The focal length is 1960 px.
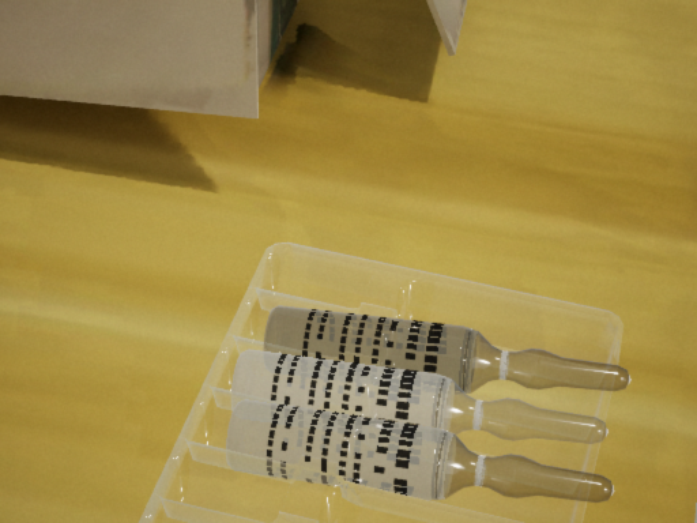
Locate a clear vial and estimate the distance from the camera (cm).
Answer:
(364, 462), 46.8 cm

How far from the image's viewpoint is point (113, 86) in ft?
1.83

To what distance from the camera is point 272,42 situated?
24.60 inches

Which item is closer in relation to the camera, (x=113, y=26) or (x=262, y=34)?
(x=113, y=26)

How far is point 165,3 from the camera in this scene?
0.55m

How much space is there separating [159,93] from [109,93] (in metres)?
0.01

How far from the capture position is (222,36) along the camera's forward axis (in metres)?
0.55

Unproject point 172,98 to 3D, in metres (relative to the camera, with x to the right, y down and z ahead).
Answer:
(-0.050, -0.046, 0.555)

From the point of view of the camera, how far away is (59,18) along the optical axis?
557 mm

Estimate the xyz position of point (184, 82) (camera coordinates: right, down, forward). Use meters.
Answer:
(-0.046, -0.051, 0.554)

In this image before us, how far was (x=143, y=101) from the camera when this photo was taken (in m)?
0.56

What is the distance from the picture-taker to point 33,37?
55.9 cm

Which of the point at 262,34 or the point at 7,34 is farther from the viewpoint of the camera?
the point at 262,34

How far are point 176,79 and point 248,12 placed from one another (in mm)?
28

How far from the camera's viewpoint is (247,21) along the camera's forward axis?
54.8 centimetres

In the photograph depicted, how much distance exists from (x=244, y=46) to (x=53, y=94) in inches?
2.27

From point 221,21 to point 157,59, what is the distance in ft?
0.07
